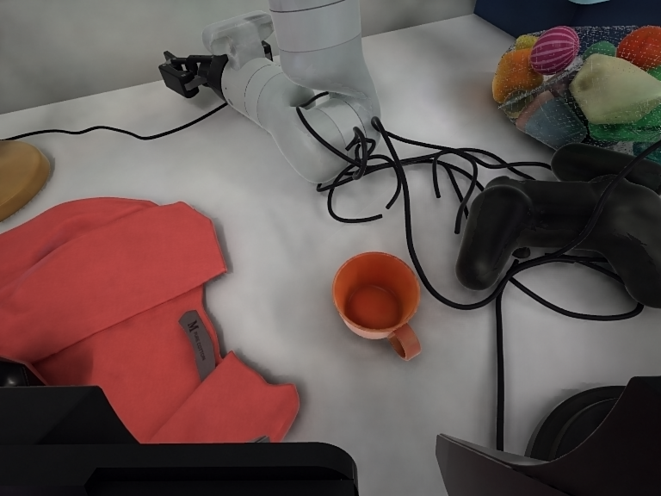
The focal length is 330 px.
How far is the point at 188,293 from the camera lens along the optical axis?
27.7 centimetres

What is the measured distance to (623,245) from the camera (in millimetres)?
245

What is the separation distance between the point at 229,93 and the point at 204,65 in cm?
7.7

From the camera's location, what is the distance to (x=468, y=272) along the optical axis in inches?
9.75

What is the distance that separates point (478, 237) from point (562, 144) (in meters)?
0.184

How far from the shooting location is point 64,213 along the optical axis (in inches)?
12.46

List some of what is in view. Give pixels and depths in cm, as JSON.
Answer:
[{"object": "orange cup", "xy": [388, 287], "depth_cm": 26.5}]

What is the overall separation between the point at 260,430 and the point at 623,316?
0.885 feet

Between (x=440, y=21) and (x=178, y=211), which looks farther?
(x=440, y=21)

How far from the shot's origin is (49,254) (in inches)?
11.43

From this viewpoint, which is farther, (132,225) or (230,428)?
(132,225)

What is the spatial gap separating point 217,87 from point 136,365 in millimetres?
338

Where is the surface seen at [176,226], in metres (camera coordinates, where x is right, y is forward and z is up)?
(-0.143, 0.307, 0.020)

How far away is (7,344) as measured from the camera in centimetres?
24.8

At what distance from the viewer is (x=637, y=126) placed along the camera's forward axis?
0.314 metres

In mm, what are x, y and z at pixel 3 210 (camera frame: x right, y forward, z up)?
(-344, 348, 39)

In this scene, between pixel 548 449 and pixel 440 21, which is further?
pixel 440 21

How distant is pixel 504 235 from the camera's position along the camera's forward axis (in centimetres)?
24.7
